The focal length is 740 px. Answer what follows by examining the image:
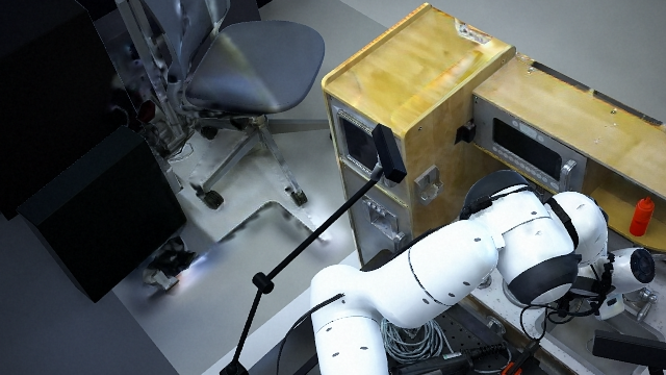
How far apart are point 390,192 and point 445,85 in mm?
308

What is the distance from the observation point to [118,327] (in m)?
2.639

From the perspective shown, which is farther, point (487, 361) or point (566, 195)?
point (487, 361)

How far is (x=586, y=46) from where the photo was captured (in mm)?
3213

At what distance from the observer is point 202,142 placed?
3186 mm

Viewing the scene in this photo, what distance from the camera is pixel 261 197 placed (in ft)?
9.624

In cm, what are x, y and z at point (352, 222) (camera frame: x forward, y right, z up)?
(220.6, 5.7, -10.3)

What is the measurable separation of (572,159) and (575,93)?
0.172 meters

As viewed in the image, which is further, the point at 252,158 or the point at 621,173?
the point at 252,158

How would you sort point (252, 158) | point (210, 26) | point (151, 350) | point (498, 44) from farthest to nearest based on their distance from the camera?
1. point (252, 158)
2. point (210, 26)
3. point (151, 350)
4. point (498, 44)

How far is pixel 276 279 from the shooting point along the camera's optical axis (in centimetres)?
267.1

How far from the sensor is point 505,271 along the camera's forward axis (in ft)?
3.692

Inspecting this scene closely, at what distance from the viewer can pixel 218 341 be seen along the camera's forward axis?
8.343 ft

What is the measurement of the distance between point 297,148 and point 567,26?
52.72 inches

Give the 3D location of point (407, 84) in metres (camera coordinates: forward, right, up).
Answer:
(1.758, 0.176, 0.242)

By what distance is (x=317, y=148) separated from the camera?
306.0 cm

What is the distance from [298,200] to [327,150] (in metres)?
0.314
